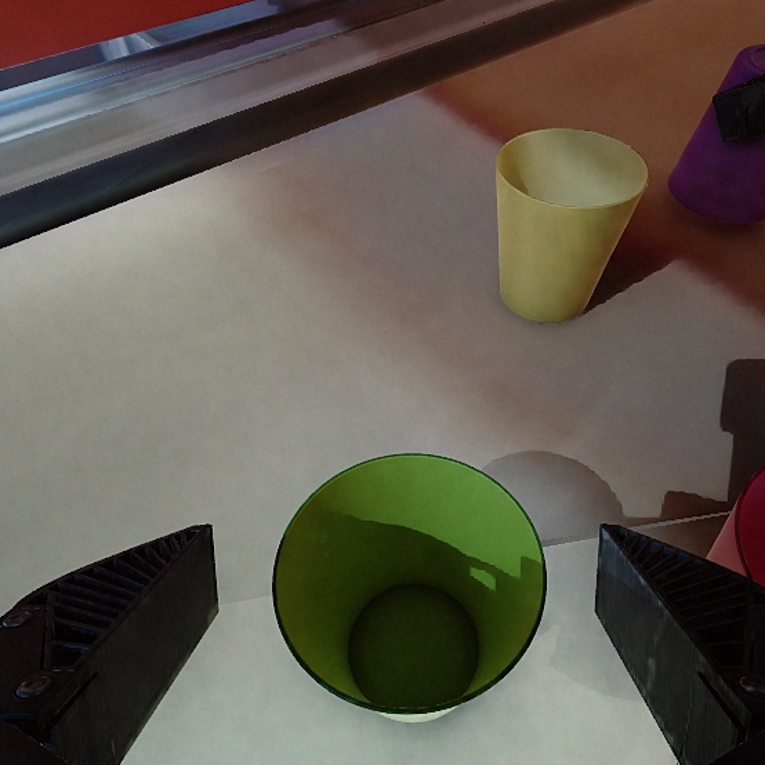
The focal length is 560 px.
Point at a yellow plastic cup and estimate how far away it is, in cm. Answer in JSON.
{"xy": [591, 188], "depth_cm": 31.5}
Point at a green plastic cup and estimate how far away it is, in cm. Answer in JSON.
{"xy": [363, 604], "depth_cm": 22.7}
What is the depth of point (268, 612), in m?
0.230
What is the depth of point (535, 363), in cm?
31.1
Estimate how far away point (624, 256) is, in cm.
36.7
